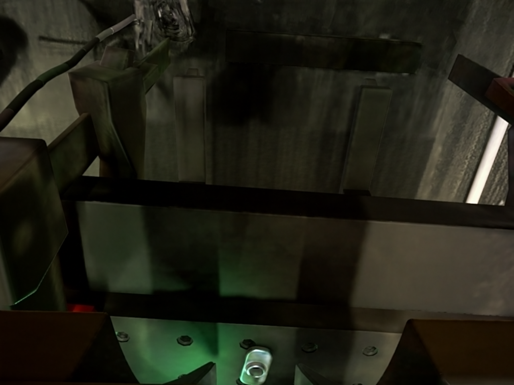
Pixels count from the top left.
To point right at point [78, 90], I need to shift 7.3 centimeters left and 9.9 centimeters up.
The axial distance from the jaws to point [142, 238] is 1.6 centimeters.
In the wrist camera view, aligning the jaws with point [368, 246] takes a move of 4.2 centimeters right and 4.8 centimeters up.
To bring the jaws onto point [142, 238] vertically in the wrist view, the gripper should travel 5.1 centimeters up.
